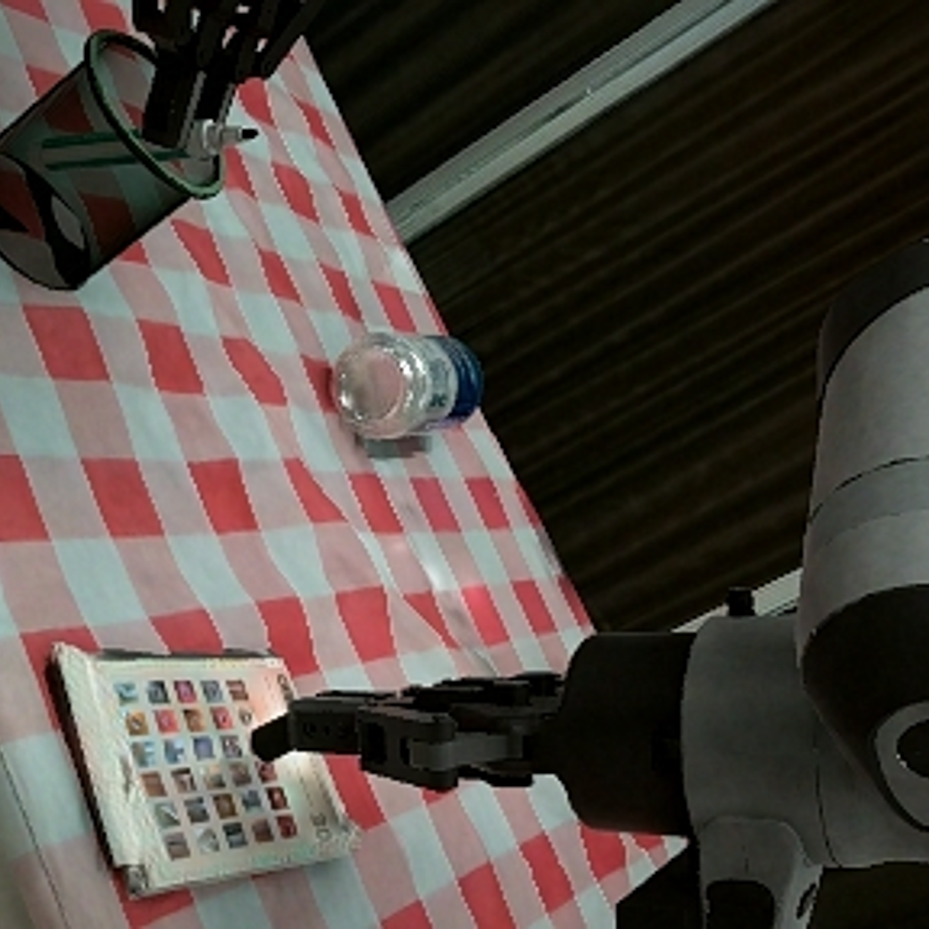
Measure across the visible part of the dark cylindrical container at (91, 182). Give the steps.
True size ≈ 7.7 cm
Edge pixels: (38, 100), (135, 241)
Size in the image = sqrt((135 - 38)^2 + (241 - 100)^2) = 171 px
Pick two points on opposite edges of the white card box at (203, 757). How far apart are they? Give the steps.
True size ≈ 9.9 cm
Edge pixels: (169, 654), (243, 876)
Size in the image = sqrt((243 - 169)^2 + (876 - 654)^2) = 234 px
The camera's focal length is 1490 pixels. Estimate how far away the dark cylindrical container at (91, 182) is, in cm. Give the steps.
Distance from the camera = focal length * true size / size in the image = 1490 * 7.7 / 171 = 67.1 cm
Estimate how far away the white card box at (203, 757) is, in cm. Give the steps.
Distance from the camera = focal length * true size / size in the image = 1490 * 9.9 / 234 = 63.0 cm
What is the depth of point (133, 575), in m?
0.668
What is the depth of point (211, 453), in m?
0.771
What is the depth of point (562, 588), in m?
1.089
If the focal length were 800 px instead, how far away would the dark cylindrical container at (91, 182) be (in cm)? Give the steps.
Distance from the camera = focal length * true size / size in the image = 800 * 7.7 / 171 = 36.0 cm
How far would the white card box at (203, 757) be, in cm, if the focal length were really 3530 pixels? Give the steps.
Distance from the camera = focal length * true size / size in the image = 3530 * 9.9 / 234 = 149.3 cm
